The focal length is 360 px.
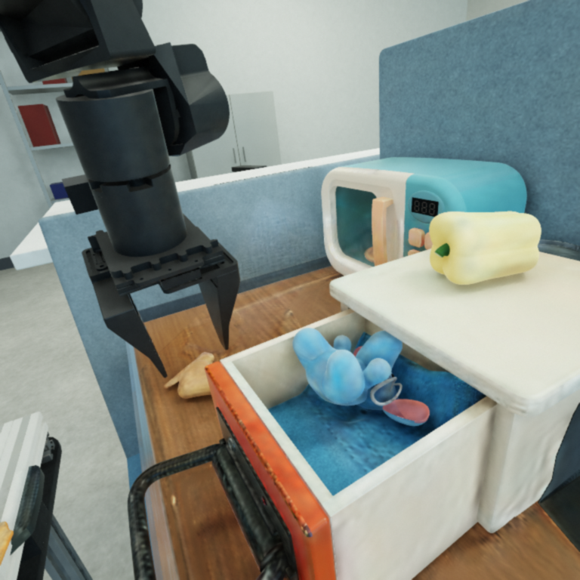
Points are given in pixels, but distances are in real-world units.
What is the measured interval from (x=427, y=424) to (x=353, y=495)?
0.085 metres

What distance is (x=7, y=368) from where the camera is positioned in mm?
1652

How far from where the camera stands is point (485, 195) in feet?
1.051

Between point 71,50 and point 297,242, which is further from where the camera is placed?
point 297,242

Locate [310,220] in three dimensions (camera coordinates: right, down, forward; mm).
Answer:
(34, -114, 585)

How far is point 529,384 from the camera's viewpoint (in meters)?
0.142

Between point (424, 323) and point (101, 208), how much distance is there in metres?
0.223

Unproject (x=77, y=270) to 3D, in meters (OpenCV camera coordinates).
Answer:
(-0.263, -0.024, 0.440)

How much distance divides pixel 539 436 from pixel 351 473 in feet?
0.299

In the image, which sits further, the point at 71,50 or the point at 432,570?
the point at 71,50

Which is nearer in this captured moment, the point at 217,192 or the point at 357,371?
the point at 357,371

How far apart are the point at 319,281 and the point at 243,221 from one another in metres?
0.146

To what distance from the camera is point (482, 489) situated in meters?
0.179

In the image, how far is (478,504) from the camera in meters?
0.184

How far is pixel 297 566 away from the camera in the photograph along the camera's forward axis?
14.5cm

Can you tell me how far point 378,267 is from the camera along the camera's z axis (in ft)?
0.878

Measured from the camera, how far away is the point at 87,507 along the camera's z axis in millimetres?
956
